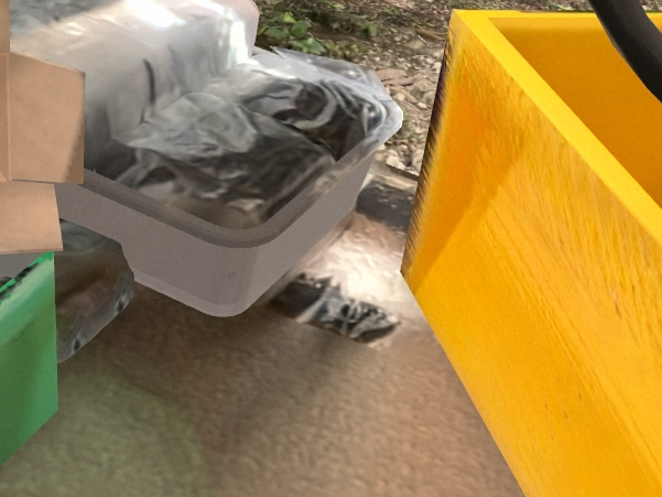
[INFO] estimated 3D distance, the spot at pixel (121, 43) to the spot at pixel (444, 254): 14.1 cm
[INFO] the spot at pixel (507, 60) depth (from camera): 34.0 cm
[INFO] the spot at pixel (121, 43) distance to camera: 40.6 cm
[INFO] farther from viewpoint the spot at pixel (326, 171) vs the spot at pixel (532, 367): the spot at pixel (326, 171)
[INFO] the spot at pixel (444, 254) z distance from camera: 39.1 cm
